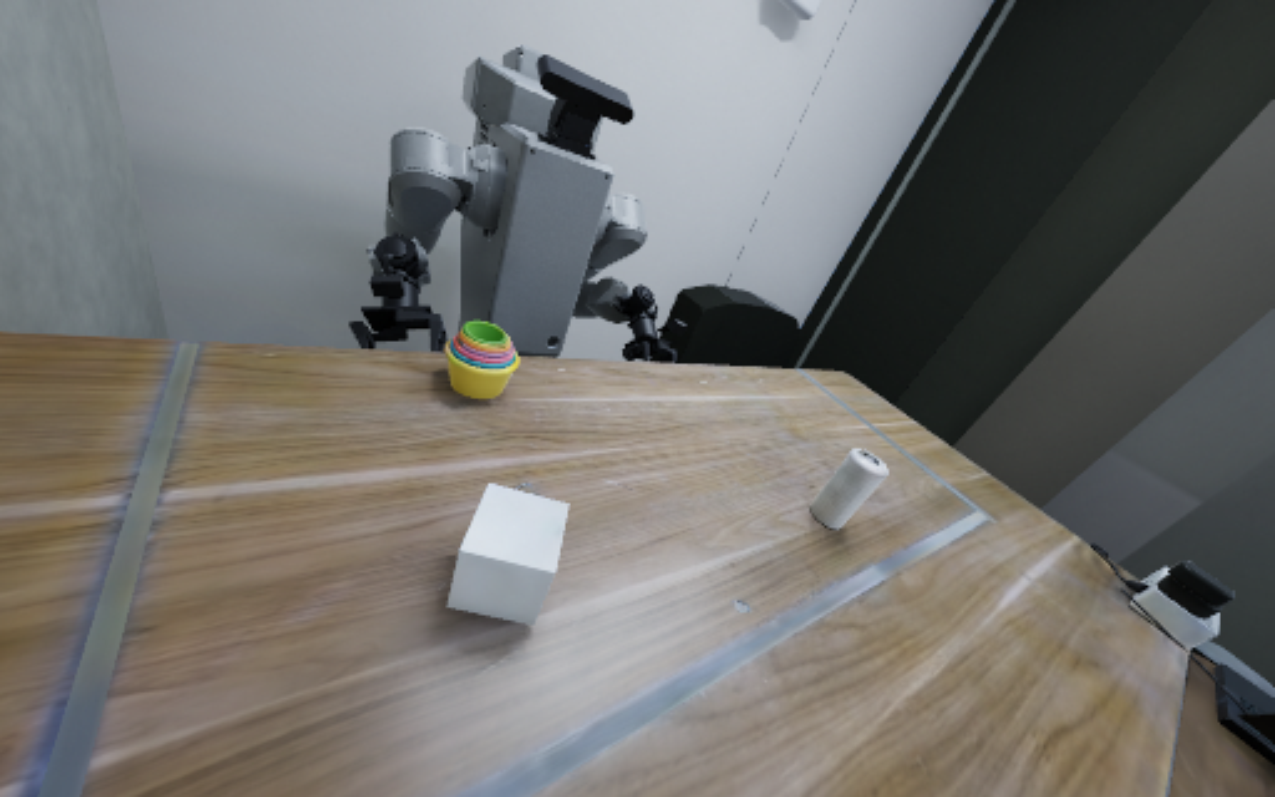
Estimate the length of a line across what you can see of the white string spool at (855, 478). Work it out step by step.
Actual size: about 11.1 cm
Edge pixels: (818, 522), (875, 455)
Apparent size = sqrt((875 - 818)^2 + (522 - 455)^2) = 88 px
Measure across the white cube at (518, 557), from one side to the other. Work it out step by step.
Actual size: about 6.7 cm
Edge pixels: (460, 543), (557, 567)
Apparent size = sqrt((557 - 460)^2 + (567 - 543)^2) = 100 px
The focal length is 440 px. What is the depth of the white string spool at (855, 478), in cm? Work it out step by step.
Distance from the camera = focal length * actual size / apparent size = 440 * 11.1 / 88 = 55.5 cm
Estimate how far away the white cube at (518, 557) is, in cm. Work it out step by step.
Distance from the camera = focal length * actual size / apparent size = 440 * 6.7 / 100 = 29.5 cm
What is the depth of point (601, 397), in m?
0.637
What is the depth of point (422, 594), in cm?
32.1
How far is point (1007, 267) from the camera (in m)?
1.794
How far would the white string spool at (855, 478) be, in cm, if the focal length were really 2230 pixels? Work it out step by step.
Distance from the camera = focal length * actual size / apparent size = 2230 * 11.1 / 88 = 281.3 cm
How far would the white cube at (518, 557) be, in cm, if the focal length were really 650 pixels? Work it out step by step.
Distance from the camera = focal length * actual size / apparent size = 650 * 6.7 / 100 = 43.5 cm
